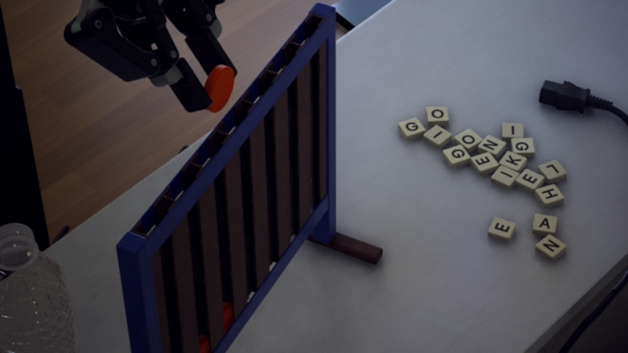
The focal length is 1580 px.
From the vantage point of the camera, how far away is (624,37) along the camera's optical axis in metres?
1.502

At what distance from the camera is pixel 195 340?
1105 millimetres

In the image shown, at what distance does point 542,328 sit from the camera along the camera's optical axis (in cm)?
124.6

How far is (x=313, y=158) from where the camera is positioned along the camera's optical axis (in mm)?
1237

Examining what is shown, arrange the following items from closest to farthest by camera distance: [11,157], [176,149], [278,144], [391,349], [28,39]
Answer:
[278,144] → [391,349] → [11,157] → [176,149] → [28,39]

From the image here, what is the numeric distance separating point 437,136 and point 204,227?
0.393 m

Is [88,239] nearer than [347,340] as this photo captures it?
No

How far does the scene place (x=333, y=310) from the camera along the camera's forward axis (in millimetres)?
1261

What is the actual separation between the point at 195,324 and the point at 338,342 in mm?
175

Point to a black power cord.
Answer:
[562,99]

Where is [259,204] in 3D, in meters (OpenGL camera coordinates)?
(-0.039, -0.020, -1.134)

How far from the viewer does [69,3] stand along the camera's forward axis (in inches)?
101.49

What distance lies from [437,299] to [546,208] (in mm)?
142

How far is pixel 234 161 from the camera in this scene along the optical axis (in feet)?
3.494

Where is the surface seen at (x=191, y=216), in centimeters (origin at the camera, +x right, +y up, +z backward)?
(-8.2, -2.7, -105.7)

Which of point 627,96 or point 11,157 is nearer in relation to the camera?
point 627,96

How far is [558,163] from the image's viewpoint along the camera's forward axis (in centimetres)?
137.0

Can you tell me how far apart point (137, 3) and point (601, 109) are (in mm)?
561
